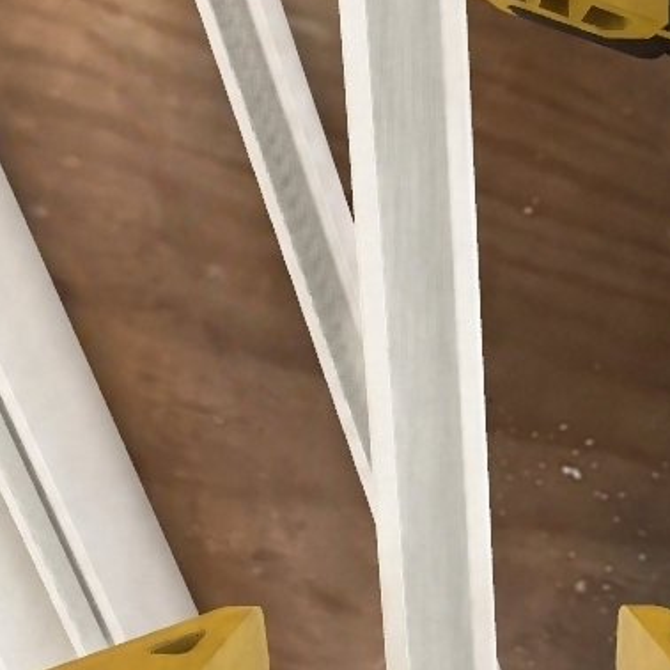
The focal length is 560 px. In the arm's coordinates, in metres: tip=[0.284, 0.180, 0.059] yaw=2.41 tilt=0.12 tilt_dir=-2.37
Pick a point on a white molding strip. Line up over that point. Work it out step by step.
White molding strip: at (431, 323)
Where the gripper would land: (437, 553)
Gap right in the picture ~ 0.000 m
Gap up in the picture ~ 0.043 m
Picture right, in the arm's axes = (cos(yaw), sin(yaw)) = (cos(2.41), sin(2.41)) = (-0.744, 0.668)
Picture up, in the arm's axes = (-sin(yaw), cos(yaw)) = (-0.668, -0.744)
Move = gap right * picture right + gap up * picture up = 0.000 * (-0.744, 0.668) + 0.043 * (-0.668, -0.744) = (-0.029, -0.032) m
Target = tip + move = (0.284, 0.180) + (-0.029, -0.032) = (0.255, 0.148) m
Distance to move = sqrt((-0.029)**2 + (-0.032)**2) = 0.043 m
Lined up already (within 0.02 m)? 0.043 >= 0.02, so no
